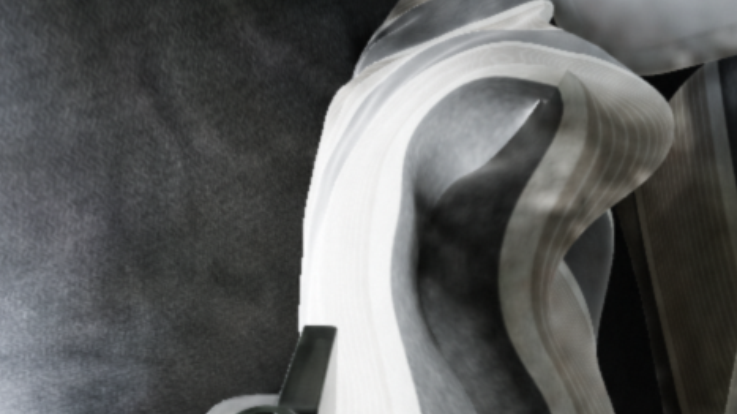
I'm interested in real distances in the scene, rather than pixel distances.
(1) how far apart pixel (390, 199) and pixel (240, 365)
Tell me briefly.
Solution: Roughly 394 millimetres.
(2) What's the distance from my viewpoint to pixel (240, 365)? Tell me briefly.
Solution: It's about 525 millimetres away.
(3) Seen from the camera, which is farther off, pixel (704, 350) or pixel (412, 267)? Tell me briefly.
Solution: Probably pixel (704, 350).
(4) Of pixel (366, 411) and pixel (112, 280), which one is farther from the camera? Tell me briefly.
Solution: Farther: pixel (112, 280)
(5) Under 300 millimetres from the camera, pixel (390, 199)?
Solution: Yep
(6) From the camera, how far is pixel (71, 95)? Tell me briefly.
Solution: Close to 388 millimetres.
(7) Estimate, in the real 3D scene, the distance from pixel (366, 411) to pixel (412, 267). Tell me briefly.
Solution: About 73 millimetres, straight-line.
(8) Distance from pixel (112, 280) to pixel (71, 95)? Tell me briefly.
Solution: About 114 millimetres apart.
